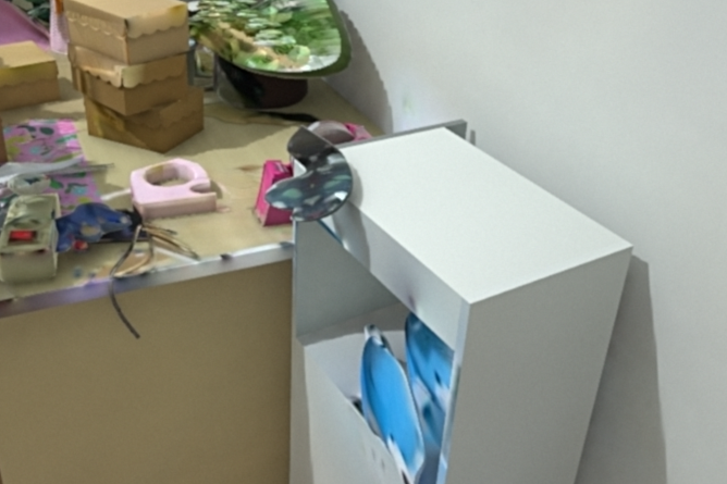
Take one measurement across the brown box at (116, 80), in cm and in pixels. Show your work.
Physical size ≈ 17.5 cm
Endpoints: (71, 77), (187, 87)
Apparent size = √((187 - 71)² + (87 - 77)²) = 116 px
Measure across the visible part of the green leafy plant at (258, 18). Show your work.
Physical size ≈ 24.7 cm
Endpoints: (198, 4), (350, 40)
Apparent size = √((350 - 198)² + (40 - 4)²) = 156 px
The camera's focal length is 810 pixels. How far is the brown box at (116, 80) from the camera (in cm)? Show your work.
Depth = focal length · physical size / apparent size = 810 · 17.5 / 116 = 122.2 cm
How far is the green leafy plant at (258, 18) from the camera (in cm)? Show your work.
Depth = focal length · physical size / apparent size = 810 · 24.7 / 156 = 128.2 cm
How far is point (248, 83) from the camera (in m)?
1.36
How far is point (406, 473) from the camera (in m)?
0.85
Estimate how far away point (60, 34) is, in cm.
154.8
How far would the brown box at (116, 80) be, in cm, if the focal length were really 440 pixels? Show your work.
Depth = focal length · physical size / apparent size = 440 · 17.5 / 116 = 66.4 cm
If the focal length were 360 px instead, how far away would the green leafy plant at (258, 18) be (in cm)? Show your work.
Depth = focal length · physical size / apparent size = 360 · 24.7 / 156 = 57.0 cm
